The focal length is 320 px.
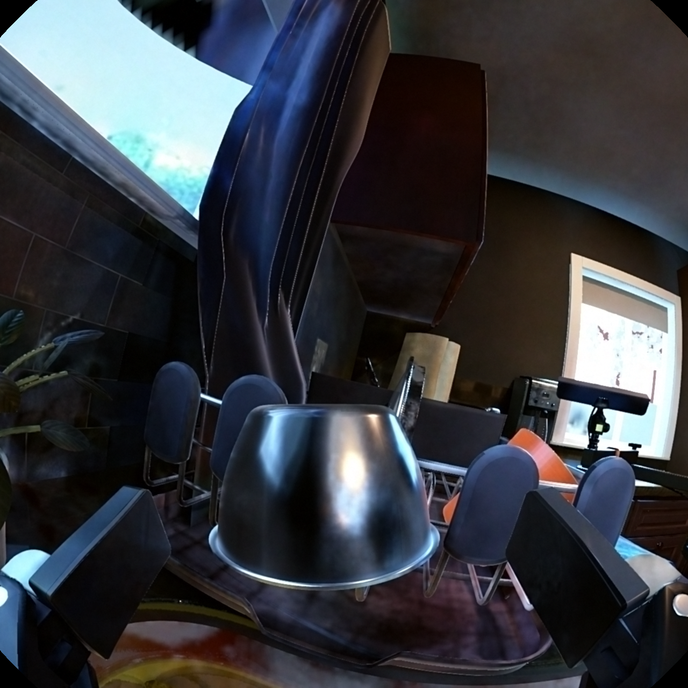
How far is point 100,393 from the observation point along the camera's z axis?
17.7 centimetres

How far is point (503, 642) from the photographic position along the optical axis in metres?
0.12

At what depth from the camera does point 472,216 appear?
65.4 cm

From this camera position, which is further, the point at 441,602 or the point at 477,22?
the point at 477,22

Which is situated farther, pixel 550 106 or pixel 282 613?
pixel 550 106

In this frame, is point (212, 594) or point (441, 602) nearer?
point (212, 594)

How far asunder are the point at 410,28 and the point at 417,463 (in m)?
1.50

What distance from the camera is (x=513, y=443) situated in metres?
0.19

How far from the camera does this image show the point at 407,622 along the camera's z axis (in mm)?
143

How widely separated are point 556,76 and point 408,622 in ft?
5.48

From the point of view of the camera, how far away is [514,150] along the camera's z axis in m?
1.32

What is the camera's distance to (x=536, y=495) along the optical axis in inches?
2.13

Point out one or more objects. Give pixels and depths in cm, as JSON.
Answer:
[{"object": "potted plant", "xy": [13, 393], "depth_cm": 8.2}, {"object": "steel bowl", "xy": [317, 532], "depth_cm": 7.6}]

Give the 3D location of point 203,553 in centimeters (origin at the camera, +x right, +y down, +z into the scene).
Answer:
(-9.7, 14.4, 17.1)

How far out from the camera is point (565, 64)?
692 millimetres

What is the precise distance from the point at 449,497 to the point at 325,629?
0.717ft

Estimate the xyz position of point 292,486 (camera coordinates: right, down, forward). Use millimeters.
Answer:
(-14, 40, 82)
